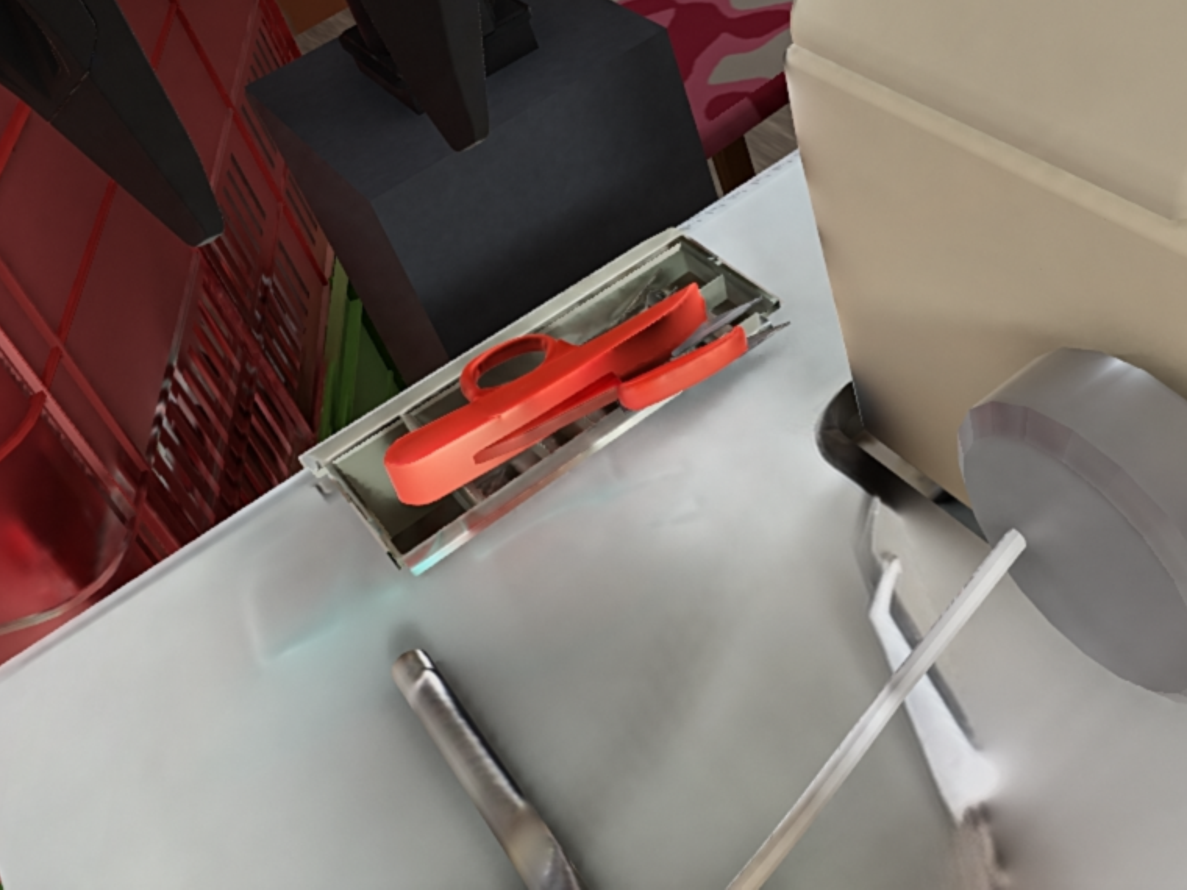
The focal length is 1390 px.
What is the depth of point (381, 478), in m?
0.420
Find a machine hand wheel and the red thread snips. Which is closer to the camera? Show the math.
Machine hand wheel: at (1117, 453), depth ≈ 22.4 cm
Red thread snips: at (536, 416), depth ≈ 38.2 cm
Depths: 22.4 < 38.2
Closer: machine hand wheel
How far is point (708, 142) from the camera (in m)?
1.108
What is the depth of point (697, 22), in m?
1.240
